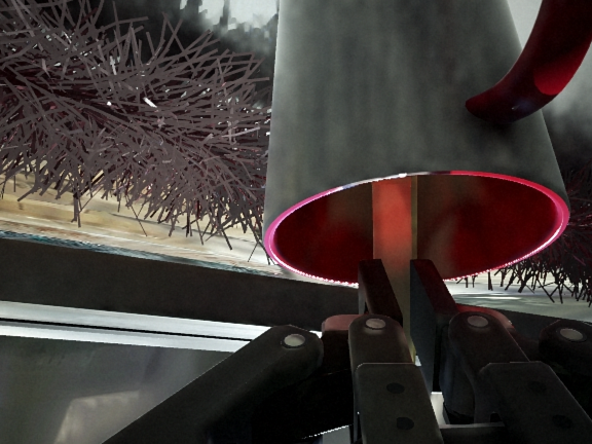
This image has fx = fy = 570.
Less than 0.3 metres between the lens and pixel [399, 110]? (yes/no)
Yes
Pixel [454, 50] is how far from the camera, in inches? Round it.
6 inches
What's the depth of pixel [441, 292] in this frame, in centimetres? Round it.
14 centimetres
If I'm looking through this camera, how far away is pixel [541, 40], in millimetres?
113 millimetres
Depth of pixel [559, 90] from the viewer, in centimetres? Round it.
12 centimetres
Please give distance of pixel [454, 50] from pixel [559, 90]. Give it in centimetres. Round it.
3 centimetres
